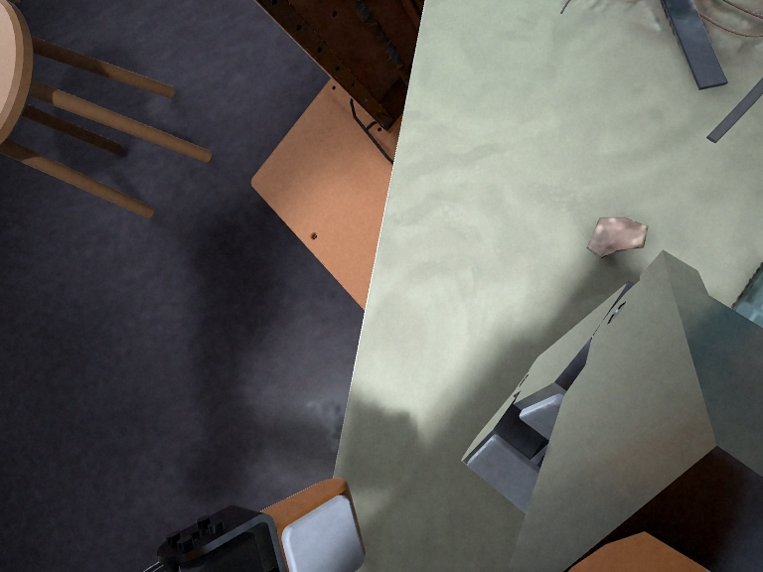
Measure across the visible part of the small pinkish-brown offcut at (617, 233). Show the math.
Physical span: about 1.4 cm
Endpoints: (617, 217), (617, 251)
Span in pixels = 251 - 217 = 34 px
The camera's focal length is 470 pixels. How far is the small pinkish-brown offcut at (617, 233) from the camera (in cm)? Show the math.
Distance = focal length * physical span / span in pixels = 470 * 1.4 / 34 = 19.4 cm
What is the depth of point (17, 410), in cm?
148.0
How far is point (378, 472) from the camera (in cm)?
23.1
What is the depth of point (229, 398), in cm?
118.6
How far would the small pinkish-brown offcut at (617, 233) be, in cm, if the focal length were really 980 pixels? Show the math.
Distance = focal length * physical span / span in pixels = 980 * 1.4 / 34 = 40.4 cm
